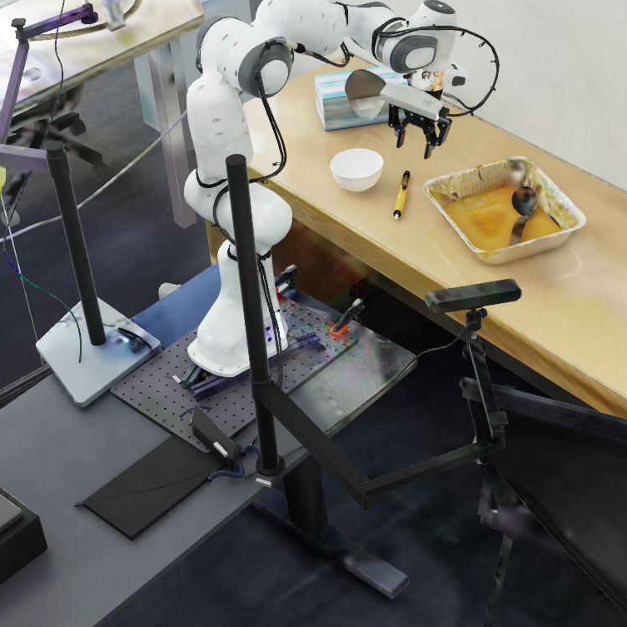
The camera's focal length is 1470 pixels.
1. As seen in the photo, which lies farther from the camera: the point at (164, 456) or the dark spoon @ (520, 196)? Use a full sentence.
From the camera's viewpoint, the farther of the point at (164, 456) and the dark spoon @ (520, 196) is the dark spoon @ (520, 196).
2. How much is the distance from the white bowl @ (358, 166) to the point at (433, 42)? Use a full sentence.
Measured in 3D, the distance from the white bowl @ (358, 166) to the point at (433, 42) is 0.60 m.
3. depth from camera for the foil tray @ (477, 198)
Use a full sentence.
The camera sees the foil tray @ (477, 198) at a depth of 3.41 m.
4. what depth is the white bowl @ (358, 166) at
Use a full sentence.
Looking through the camera, the white bowl @ (358, 166) is about 3.51 m away.
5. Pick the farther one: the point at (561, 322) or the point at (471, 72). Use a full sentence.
Measured from the camera, the farther of the point at (561, 322) and the point at (471, 72) is the point at (471, 72).
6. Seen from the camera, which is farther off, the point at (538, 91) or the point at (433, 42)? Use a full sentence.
Between the point at (538, 91) and the point at (433, 42), the greater distance from the camera belongs to the point at (538, 91).
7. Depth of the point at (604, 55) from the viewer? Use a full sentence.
The distance from the camera to the point at (604, 55) comes out to 3.29 m.
